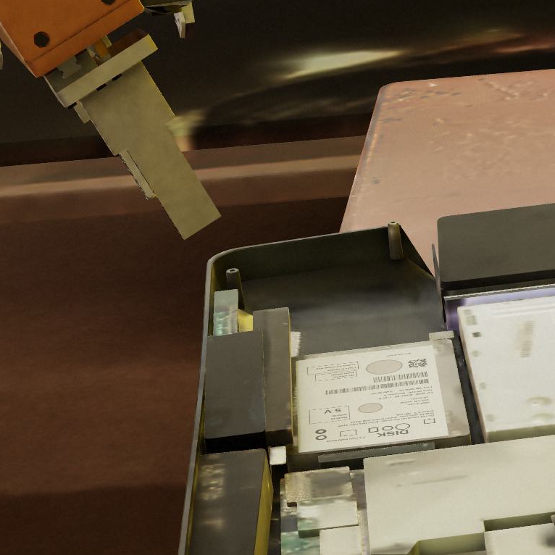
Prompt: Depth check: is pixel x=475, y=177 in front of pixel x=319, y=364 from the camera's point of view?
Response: No.

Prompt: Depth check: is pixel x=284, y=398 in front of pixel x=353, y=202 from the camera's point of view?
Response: Yes.

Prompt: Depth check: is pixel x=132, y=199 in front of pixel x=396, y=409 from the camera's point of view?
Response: No.

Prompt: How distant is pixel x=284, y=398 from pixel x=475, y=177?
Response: 362 mm.

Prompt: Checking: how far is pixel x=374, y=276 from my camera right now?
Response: 1061 mm.

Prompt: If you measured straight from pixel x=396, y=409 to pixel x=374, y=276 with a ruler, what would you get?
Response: 161 mm.

